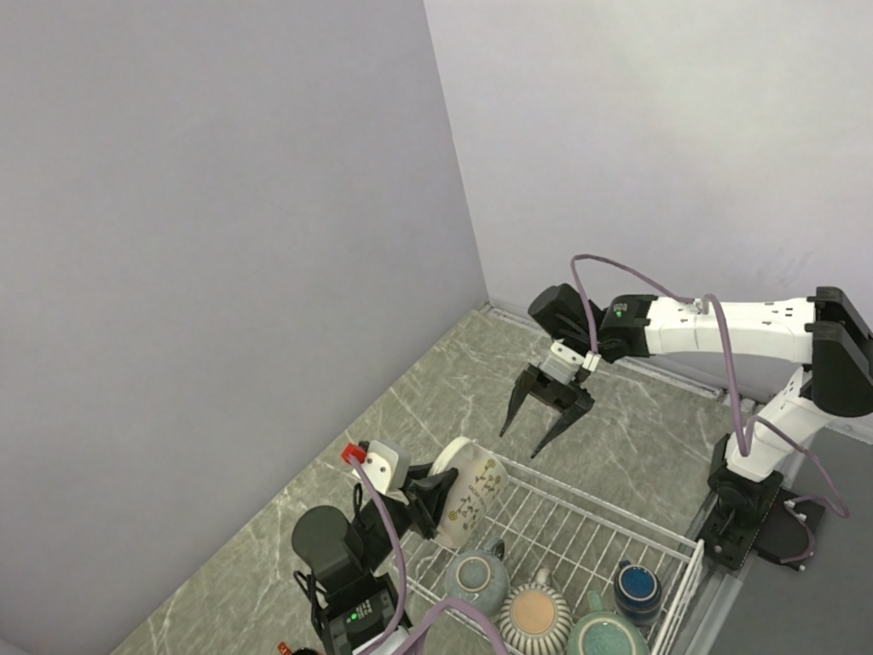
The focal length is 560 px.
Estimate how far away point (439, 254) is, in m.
1.336
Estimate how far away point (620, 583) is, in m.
0.777
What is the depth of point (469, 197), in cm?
133.2
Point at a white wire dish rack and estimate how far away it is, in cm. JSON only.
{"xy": [575, 508], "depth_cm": 95.3}
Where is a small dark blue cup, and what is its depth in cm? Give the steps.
Pixel: (643, 589)
Edge pixels: (613, 593), (662, 593)
Span in pixels = 662 - 613 = 49 px
Physical span ≈ 6.5 cm
Distance from the camera = focal length × physical span / span in pixels = 560 × 6.5 / 49 = 74.3 cm
